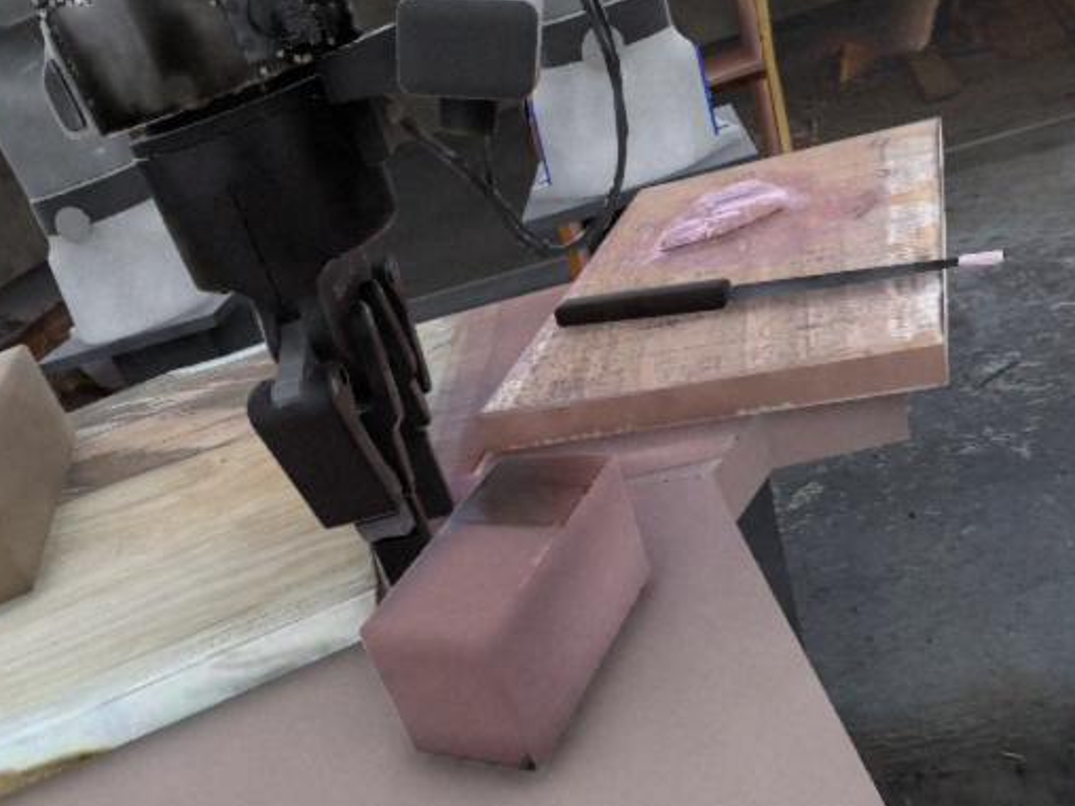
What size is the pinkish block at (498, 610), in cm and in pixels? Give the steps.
True size ≈ 10.8 cm
Endpoints: (420, 752), (587, 452)
Size in the image = sqrt((587 - 420)^2 + (752 - 452)^2) = 343 px
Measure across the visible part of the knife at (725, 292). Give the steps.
True size ≈ 21.0 cm
Endpoints: (554, 315), (1002, 256)
Size in the image = sqrt((1002 - 554)^2 + (315 - 256)^2) = 452 px
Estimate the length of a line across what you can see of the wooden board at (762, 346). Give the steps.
True size ≈ 20.1 cm
Endpoints: (499, 385), (947, 319)
Size in the image = sqrt((947 - 499)^2 + (385 - 319)^2) = 453 px
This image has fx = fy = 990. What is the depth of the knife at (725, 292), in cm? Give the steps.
Depth = focal length * true size / size in the image = 990 * 21.0 / 452 = 46.0 cm
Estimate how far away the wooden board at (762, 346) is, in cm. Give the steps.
Depth = focal length * true size / size in the image = 990 * 20.1 / 453 = 43.9 cm
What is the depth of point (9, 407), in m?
0.531
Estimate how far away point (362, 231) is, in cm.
31.2
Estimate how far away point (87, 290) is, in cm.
94.3
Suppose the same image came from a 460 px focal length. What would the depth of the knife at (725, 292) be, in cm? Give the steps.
Depth = focal length * true size / size in the image = 460 * 21.0 / 452 = 21.4 cm
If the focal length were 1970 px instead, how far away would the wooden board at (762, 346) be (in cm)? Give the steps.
Depth = focal length * true size / size in the image = 1970 * 20.1 / 453 = 87.4 cm
